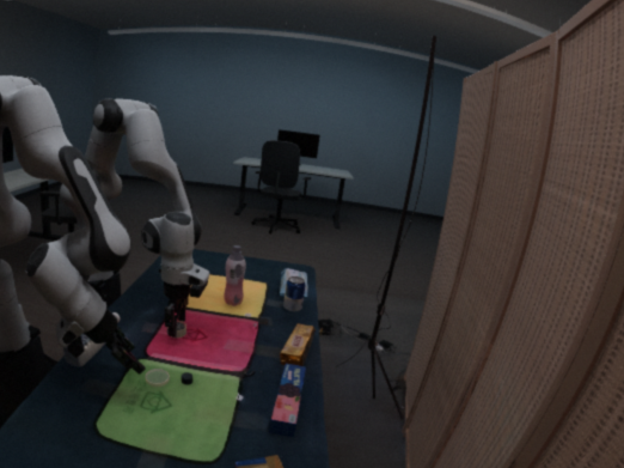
1. Does point (93, 345) appear closer to the camera than point (540, 449) in this picture? Return a boolean.
false
2. Does the green towel at (184, 435) appear closer to the camera than the golden snack package at (295, 340) in this picture? Return a boolean.
true
3. Does point (134, 380) appear closer to the camera than the pink towel at (214, 340) in this picture? Return a boolean.
true
4. Does point (172, 260) appear closer to the camera than point (115, 344) in this picture? Return a boolean.
false
5. Does point (11, 318) appear closer to the camera than point (609, 137) in this picture? Return a boolean.
false
6. The pink towel at (214, 340) from the golden snack package at (295, 340), distance in centimetres? Number only.
23.6
7. What's the spatial distance between point (609, 137) and the green towel at (184, 435) in centimetres? Number only.
96.8
